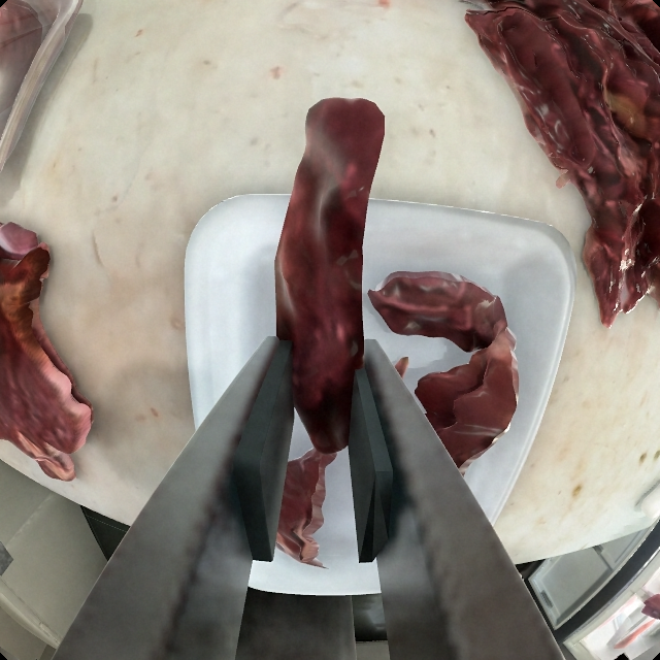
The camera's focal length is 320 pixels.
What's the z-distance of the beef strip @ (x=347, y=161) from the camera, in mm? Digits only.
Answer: 43
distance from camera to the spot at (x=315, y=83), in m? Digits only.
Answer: 0.099
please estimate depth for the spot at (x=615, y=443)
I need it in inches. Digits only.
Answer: 5.7
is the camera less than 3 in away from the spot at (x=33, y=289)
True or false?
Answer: false
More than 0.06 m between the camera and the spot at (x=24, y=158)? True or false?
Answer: true
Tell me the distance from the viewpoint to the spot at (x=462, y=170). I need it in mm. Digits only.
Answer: 109
